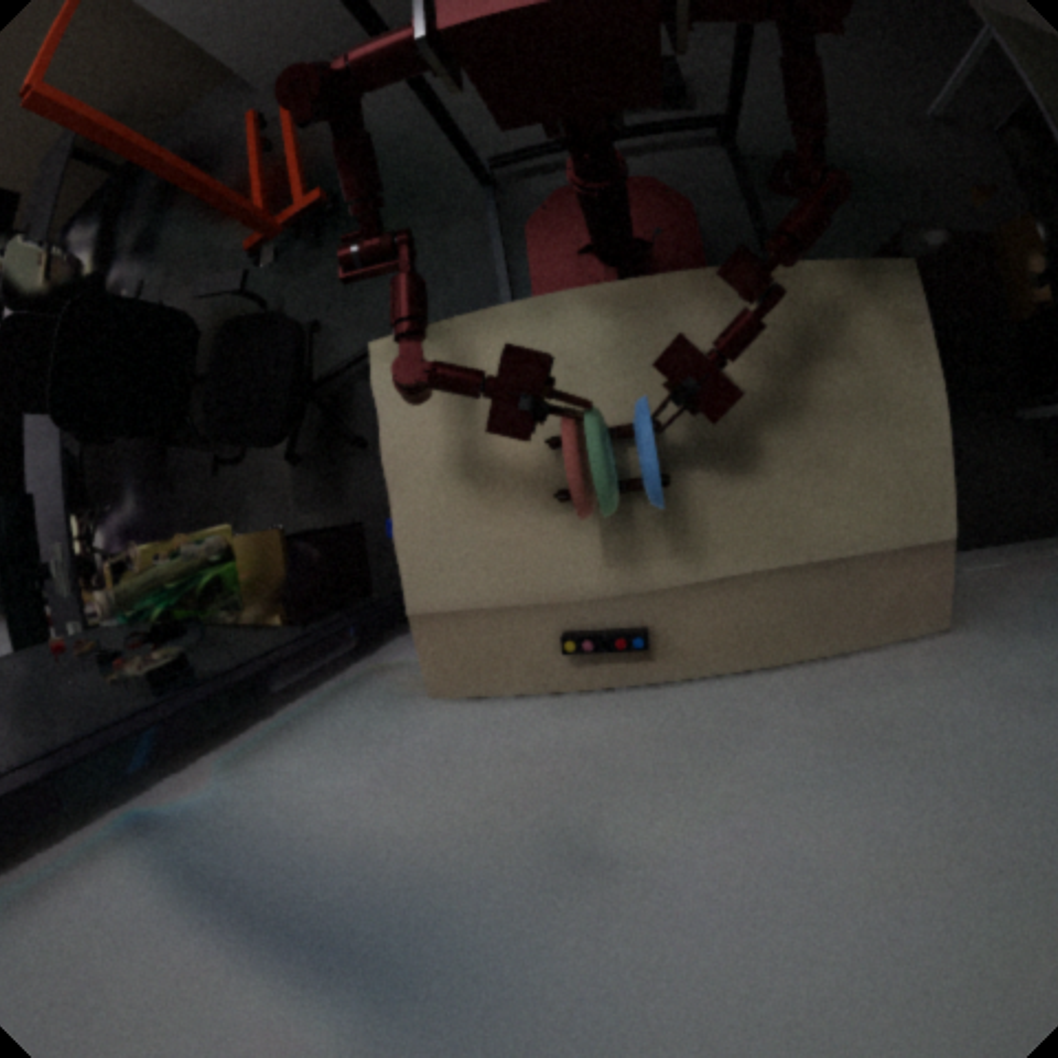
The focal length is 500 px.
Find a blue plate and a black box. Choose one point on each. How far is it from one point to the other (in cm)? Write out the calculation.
Blue plate: at (644, 461), depth ≈ 73.0 cm
Black box: at (629, 635), depth ≈ 92.0 cm
Gap across the image ≈ 30.3 cm
Depth gap = 92.0 − 73.0 = 19.0 cm
Distance = √(gap across the image² + depth gap²) = √(30.3² + 19.0²) = 35.8 cm
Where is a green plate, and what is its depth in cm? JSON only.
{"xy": [605, 479], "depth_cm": 75.0}
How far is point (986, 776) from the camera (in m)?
0.380
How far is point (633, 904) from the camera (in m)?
0.407
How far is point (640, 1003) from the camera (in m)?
0.278
